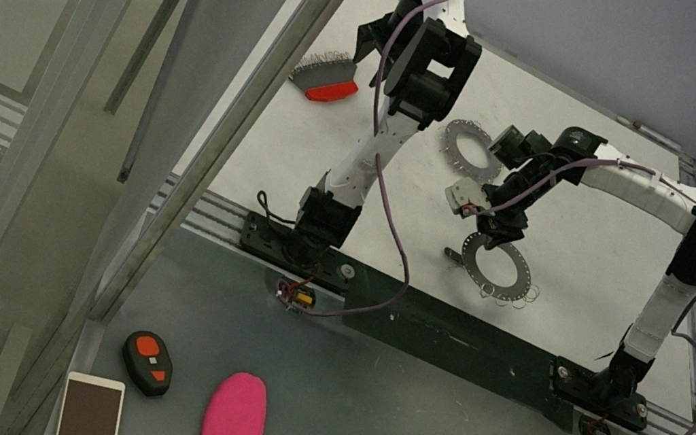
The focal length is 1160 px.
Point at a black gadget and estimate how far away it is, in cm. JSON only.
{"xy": [145, 368], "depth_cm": 160.7}
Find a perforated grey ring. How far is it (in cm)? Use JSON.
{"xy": [486, 170], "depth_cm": 222.8}
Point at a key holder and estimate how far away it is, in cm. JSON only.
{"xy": [338, 84], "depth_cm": 215.5}
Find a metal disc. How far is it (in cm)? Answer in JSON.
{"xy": [482, 281], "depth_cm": 193.6}
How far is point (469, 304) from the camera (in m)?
2.033
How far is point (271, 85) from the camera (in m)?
1.253
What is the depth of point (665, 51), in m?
2.453
